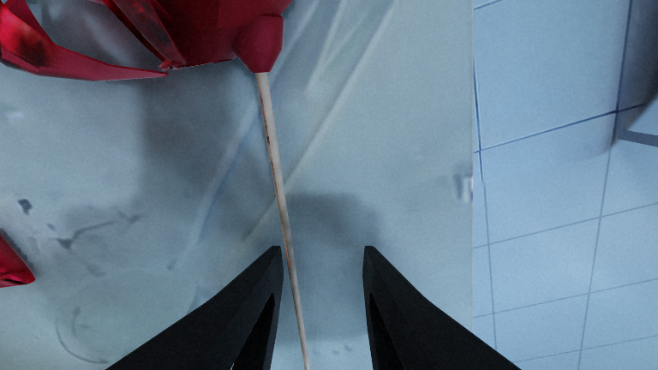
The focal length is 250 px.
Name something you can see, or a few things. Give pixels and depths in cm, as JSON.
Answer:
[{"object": "red rose", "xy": [253, 27], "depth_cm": 4.3}]

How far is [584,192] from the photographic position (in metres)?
0.88

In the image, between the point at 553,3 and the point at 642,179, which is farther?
the point at 642,179

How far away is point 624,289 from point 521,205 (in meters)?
0.71

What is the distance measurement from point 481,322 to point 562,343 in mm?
456

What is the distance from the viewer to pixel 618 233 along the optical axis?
37.28 inches

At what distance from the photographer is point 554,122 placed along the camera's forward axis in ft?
2.55

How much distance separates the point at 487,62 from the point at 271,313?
880 mm

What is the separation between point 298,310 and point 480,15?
2.839ft

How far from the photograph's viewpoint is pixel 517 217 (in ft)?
3.01

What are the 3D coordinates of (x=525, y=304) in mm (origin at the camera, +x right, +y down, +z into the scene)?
(875, 532, 1100)

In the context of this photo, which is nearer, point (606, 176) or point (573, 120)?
point (573, 120)

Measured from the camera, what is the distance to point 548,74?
28.33 inches

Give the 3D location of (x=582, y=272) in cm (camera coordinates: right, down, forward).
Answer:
(105.1, 36.5, 102.6)

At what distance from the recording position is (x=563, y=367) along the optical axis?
1285mm

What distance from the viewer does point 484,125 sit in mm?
779

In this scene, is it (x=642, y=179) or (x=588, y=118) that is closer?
(x=588, y=118)

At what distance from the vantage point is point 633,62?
0.71m
